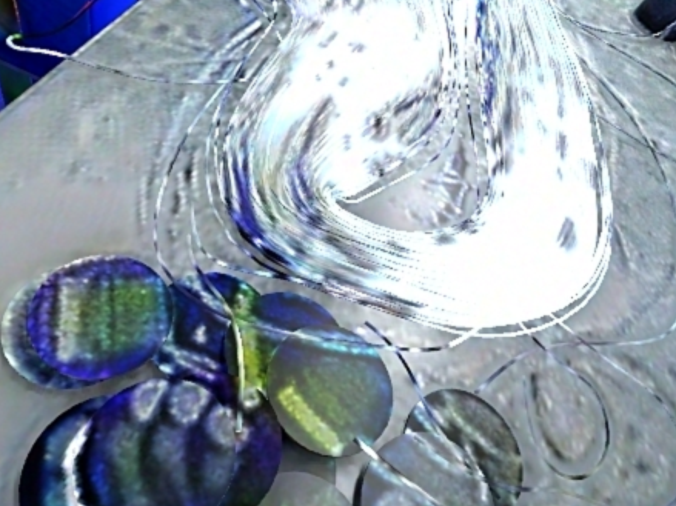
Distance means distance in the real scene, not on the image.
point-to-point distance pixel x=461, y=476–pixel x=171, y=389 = 2.9 in
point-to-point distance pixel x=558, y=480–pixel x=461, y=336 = 1.7 in
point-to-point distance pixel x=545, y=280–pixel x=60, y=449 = 5.7 in
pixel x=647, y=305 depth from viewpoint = 7.8 in
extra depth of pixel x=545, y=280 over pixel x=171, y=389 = 2.2 in
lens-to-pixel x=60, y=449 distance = 4.6 in
